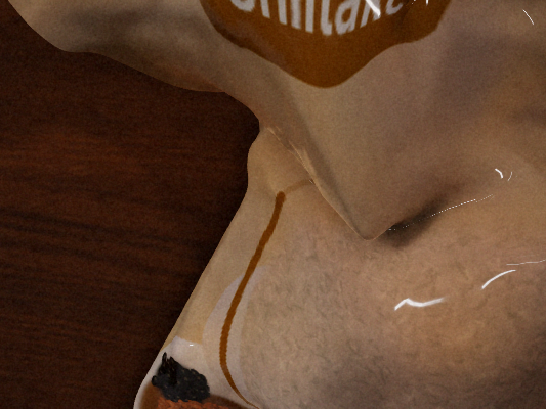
The estimated depth of the spot at pixel (x=425, y=280) from the camera is 17.3 cm.
From the lens, the spot at pixel (x=487, y=55) is about 16.7 cm away.
The spot at pixel (x=35, y=237) lies at roughly 23.8 cm from the camera.
Out of the spot at pixel (x=254, y=111) and the spot at pixel (x=180, y=214), the one further from the camera is the spot at pixel (x=180, y=214).
Measured from the camera, the spot at pixel (x=307, y=274) is 19.5 cm away.
From where the picture was taken, the spot at pixel (x=283, y=290) is about 20.1 cm away.
